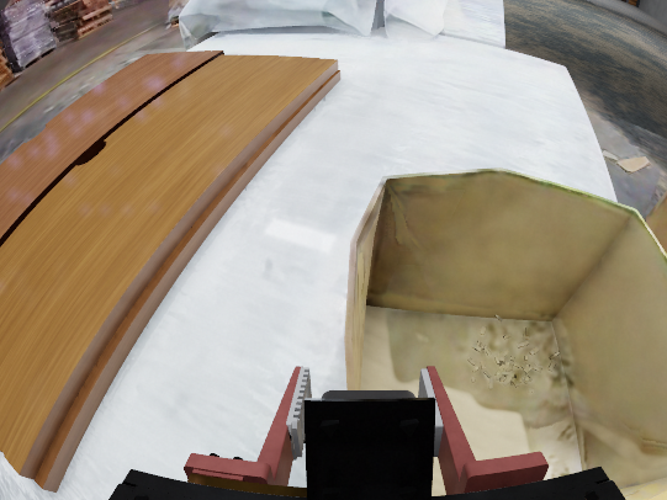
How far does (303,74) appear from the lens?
669mm

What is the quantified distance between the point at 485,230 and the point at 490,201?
0.028m

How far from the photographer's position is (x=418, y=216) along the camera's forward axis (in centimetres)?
27.5

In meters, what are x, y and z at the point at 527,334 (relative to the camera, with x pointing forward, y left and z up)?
(0.335, -0.199, -0.088)

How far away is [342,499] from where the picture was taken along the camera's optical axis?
66 millimetres

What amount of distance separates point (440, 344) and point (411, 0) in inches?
40.14

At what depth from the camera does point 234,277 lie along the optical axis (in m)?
0.418

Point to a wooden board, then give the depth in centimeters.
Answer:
(57, 469), 25.2 centimeters

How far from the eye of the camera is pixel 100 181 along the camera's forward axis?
19.20 inches

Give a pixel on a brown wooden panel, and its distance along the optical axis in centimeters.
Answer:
(105, 259), 38.3 centimeters

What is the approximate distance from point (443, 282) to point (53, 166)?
695 millimetres

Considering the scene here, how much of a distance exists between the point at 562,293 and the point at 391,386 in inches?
7.55

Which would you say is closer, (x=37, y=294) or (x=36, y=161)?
(x=37, y=294)

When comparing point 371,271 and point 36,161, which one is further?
point 36,161

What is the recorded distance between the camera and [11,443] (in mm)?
233

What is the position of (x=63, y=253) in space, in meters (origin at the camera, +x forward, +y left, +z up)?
(0.395, 0.359, -0.003)

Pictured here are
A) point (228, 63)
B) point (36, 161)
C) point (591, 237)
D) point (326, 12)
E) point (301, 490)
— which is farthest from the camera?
point (326, 12)

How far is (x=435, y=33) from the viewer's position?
955 mm

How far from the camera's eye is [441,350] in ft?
1.111
